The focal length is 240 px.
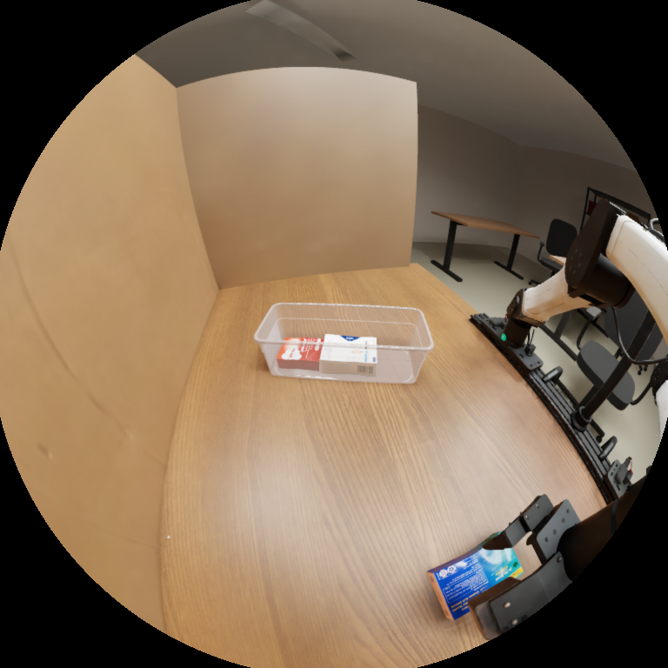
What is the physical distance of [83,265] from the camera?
0.588 feet

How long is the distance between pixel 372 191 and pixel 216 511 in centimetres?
94.0

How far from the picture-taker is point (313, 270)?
0.848 m

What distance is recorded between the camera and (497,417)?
0.353 metres

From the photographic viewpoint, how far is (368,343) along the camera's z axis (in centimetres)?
47.7

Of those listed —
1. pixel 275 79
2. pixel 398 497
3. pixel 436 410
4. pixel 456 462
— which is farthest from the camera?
pixel 275 79

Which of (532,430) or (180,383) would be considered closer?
(532,430)

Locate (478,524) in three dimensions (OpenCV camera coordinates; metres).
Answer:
(0.203, 0.268, 0.211)

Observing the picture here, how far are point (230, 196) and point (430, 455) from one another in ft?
2.795

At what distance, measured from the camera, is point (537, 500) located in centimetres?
12.2

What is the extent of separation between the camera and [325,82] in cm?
44.8

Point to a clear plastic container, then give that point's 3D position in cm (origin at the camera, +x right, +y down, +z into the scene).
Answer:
(387, 357), at (9.2, 4.1, 39.8)

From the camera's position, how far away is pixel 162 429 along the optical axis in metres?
0.311

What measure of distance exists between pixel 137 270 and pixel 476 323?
0.804m

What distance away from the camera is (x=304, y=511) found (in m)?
0.257

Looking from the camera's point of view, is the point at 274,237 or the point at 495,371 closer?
the point at 495,371

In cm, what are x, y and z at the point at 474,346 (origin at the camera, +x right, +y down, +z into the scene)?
(34.8, 3.1, 51.7)

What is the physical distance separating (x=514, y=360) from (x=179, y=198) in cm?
96.7
